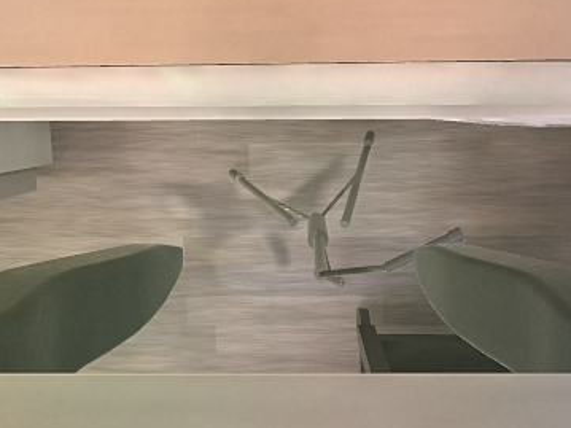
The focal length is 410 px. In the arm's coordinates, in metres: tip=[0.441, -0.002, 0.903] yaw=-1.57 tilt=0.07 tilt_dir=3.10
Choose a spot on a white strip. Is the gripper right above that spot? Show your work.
White strip: at (490, 112)
Spot straight below the gripper: (304, 133)
Offset right in the image ~ 0.079 m
Offset up in the image ~ 0.049 m
Image right, in the arm's axes = (cos(yaw), sin(yaw)) = (cos(-1.57), sin(-1.57)) = (0.001, -1.000)
Image up, in the arm's axes = (-sin(yaw), cos(yaw)) = (1.000, 0.001)
Move = offset right * image right + offset up * image up = 0.079 * (0.001, -1.000) + 0.049 * (1.000, 0.001) = (0.049, -0.079) m
Goal = tip + move = (0.441, -0.002) + (0.049, -0.079) = (0.490, -0.081) m
Distance to move = sqrt(0.049**2 + (-0.079)**2) = 0.093 m
Lined up (within 0.02 m)? 0.093 >= 0.02, so no
